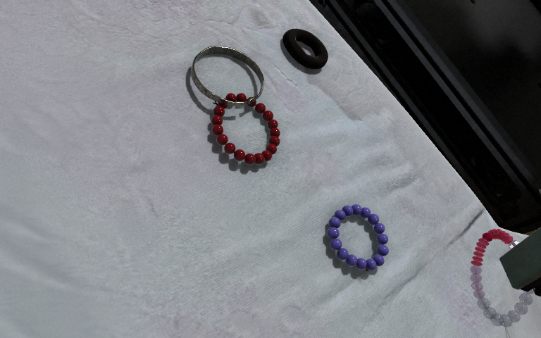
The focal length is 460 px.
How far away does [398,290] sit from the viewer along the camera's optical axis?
0.38m

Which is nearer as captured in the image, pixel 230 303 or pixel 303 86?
pixel 230 303

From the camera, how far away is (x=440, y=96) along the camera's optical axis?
0.86 m

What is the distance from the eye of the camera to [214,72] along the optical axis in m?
0.39

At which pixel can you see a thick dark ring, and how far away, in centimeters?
(303,36), 44.9 centimeters

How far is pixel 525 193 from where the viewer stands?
2.268ft

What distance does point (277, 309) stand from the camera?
1.068 feet

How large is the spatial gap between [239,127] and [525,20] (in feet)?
2.44

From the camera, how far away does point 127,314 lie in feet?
0.89

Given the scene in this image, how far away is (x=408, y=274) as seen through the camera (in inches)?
15.32

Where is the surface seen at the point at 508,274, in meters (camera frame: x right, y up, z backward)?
(0.147, -0.065, -0.281)

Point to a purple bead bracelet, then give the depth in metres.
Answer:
[372,263], 0.366 metres

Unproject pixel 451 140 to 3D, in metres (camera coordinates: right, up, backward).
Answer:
(0.305, 0.048, -0.766)

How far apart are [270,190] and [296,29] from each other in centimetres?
17.6

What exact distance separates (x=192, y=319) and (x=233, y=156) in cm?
12.8

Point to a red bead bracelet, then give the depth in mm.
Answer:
[273,125], 379 mm

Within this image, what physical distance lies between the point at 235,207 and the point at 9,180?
150 mm

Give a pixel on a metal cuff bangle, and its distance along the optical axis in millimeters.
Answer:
(241, 103), 367 millimeters

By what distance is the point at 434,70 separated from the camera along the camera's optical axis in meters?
0.71

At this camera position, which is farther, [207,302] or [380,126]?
[380,126]
